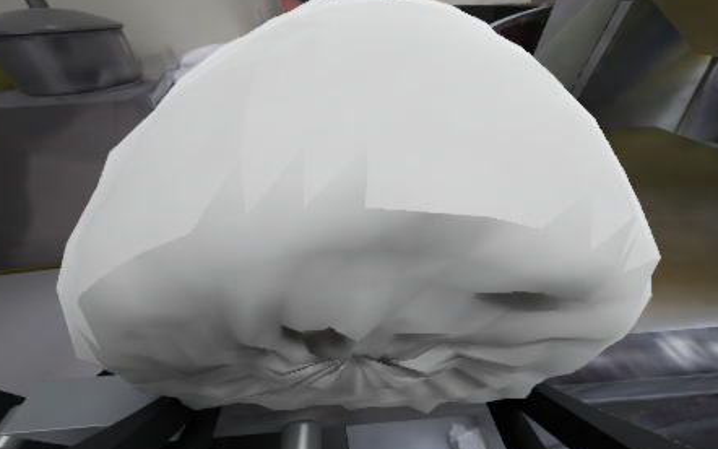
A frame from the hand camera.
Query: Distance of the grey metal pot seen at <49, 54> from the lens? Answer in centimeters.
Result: 65.5 centimeters, roughly.
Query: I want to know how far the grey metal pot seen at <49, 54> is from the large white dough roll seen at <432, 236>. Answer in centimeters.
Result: roughly 125.6 centimeters
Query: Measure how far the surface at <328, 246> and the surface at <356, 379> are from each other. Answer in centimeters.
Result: Just about 5.2 centimeters.
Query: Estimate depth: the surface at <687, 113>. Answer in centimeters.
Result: Roughly 44.2 centimeters.
